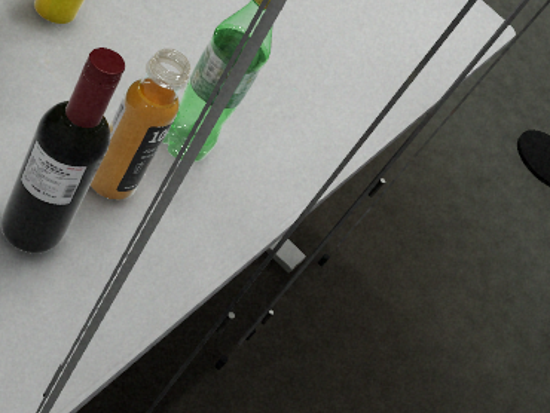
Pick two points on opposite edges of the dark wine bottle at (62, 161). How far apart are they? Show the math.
Actual size ≈ 6.0 cm
Endpoints: (28, 148), (95, 175)
Size in pixels = √((95 − 28)² + (175 − 148)²) = 72 px
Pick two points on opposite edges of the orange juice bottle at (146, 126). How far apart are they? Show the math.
Actual size ≈ 5.2 cm
Endpoints: (116, 111), (164, 136)
Size in pixels = √((164 − 116)² + (136 − 111)²) = 54 px
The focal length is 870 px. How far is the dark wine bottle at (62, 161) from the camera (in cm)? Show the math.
Distance from the camera = focal length × actual size ÷ size in pixels = 870 × 6.0 ÷ 72 = 72.5 cm
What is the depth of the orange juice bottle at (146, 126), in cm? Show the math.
Distance from the camera = focal length × actual size ÷ size in pixels = 870 × 5.2 ÷ 54 = 83.8 cm
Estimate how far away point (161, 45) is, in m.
1.09
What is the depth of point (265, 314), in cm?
166.6
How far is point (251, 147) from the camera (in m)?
1.05
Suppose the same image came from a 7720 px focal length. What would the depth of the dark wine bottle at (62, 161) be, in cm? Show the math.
Distance from the camera = focal length × actual size ÷ size in pixels = 7720 × 6.0 ÷ 72 = 643.3 cm
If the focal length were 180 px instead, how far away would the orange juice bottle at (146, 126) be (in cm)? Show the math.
Distance from the camera = focal length × actual size ÷ size in pixels = 180 × 5.2 ÷ 54 = 17.3 cm
